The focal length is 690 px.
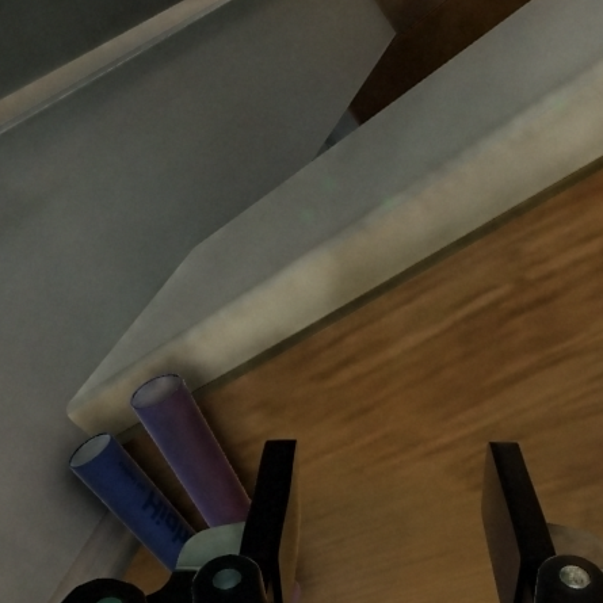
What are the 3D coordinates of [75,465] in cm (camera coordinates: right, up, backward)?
(-8.2, -6.0, -25.3)

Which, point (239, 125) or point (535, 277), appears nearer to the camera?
point (535, 277)

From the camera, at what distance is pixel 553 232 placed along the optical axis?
0.174m

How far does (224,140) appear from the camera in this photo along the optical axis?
1.509 feet

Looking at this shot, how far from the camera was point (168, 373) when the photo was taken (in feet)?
0.811

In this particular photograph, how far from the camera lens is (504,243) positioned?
0.589 ft

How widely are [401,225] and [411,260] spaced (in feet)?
0.037

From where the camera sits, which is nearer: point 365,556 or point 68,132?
point 365,556

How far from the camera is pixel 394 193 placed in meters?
0.192

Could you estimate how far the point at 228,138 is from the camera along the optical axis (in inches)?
18.28

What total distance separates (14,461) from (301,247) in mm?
132

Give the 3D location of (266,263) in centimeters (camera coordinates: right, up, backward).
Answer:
(-1.1, 1.2, -23.3)

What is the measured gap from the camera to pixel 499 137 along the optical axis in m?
0.173

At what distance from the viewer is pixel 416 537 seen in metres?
0.252

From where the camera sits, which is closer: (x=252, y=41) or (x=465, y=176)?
(x=465, y=176)

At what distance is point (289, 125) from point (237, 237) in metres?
0.250

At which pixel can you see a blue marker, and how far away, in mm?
(121, 469), 255 mm

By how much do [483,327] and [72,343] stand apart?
0.588 ft

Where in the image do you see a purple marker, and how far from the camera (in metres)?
(151, 400), 0.227 metres
